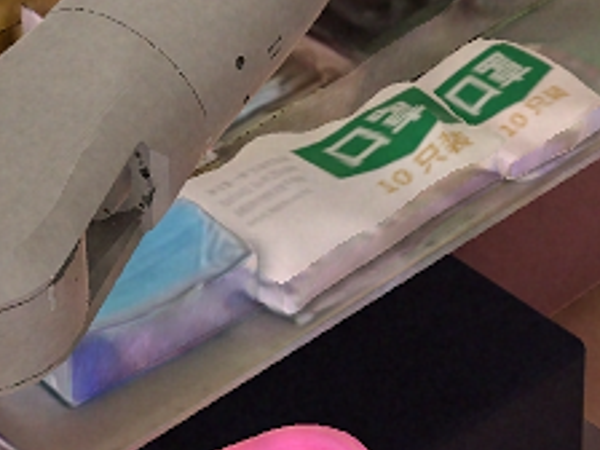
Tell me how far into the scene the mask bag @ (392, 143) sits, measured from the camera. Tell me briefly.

Estimated at 3.15 metres.

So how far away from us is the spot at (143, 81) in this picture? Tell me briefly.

The spot at (143, 81) sits about 2.00 metres away.

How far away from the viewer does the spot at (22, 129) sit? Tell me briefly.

Its depth is about 1.98 metres.

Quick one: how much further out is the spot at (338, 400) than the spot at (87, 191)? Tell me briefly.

The spot at (338, 400) is farther by 1.52 metres.

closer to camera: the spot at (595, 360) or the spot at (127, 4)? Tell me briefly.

The spot at (127, 4), I think.

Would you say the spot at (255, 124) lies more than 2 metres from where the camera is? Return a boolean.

True

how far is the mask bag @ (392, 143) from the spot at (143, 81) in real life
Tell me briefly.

roughly 1.15 metres

